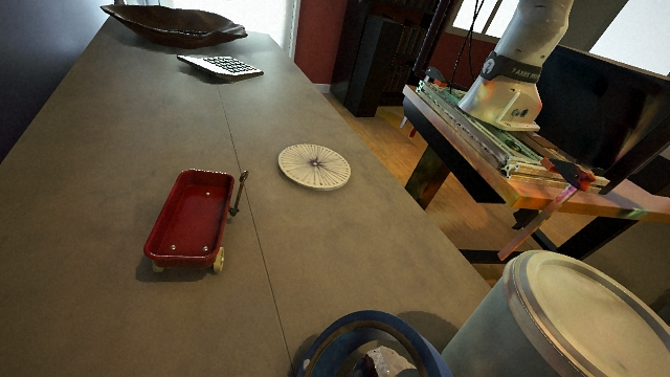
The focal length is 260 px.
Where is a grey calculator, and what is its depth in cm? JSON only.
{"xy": [214, 65], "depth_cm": 54.1}
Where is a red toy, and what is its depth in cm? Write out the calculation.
Pixel: (183, 233)
Endpoints: (161, 209), (223, 228)
Apparent span = √((223 − 161)² + (228 − 209)²) = 65 px
Actual span ≈ 5.2 cm
Depth = focal length × actual span / apparent span = 260 × 5.2 / 65 = 20.8 cm
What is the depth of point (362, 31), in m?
2.16
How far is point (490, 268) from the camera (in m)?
1.34
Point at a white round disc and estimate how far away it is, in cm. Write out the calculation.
Pixel: (293, 164)
Endpoints: (278, 158), (349, 176)
Apparent span = √((349 − 278)² + (176 − 158)²) = 73 px
Actual span ≈ 10.1 cm
Depth = focal length × actual span / apparent span = 260 × 10.1 / 73 = 36.0 cm
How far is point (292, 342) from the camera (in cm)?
19.6
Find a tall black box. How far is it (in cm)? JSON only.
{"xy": [389, 32], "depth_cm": 203.2}
